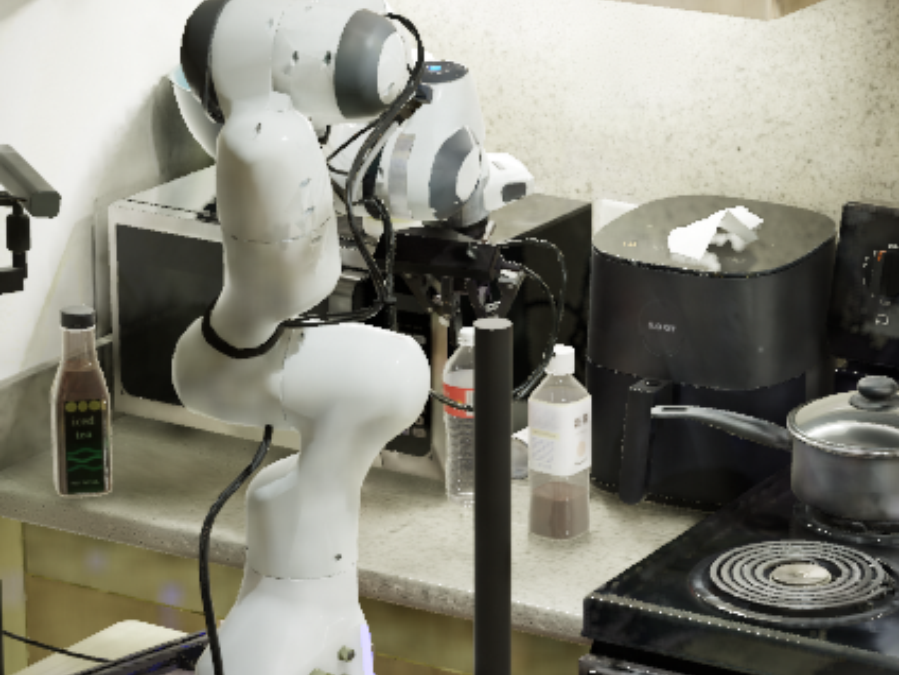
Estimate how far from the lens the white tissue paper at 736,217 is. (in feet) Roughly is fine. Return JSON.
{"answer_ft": 14}
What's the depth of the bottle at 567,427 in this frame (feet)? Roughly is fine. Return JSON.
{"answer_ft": 14}
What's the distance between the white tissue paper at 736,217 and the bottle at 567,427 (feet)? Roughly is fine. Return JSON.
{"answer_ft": 1}
